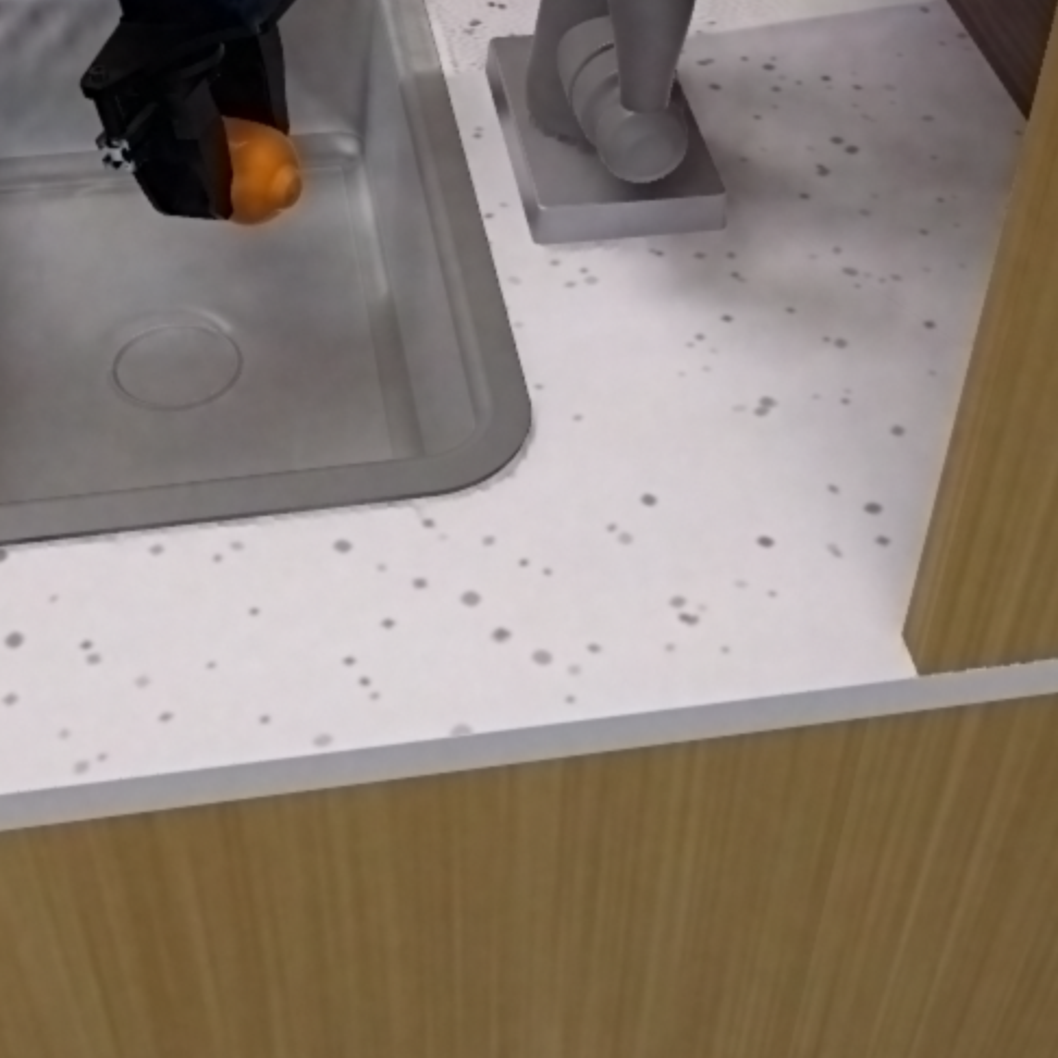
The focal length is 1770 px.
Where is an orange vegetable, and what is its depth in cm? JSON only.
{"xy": [260, 164], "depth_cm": 53.7}
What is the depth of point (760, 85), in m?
0.551
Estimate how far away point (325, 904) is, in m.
0.395
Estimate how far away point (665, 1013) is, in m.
0.457
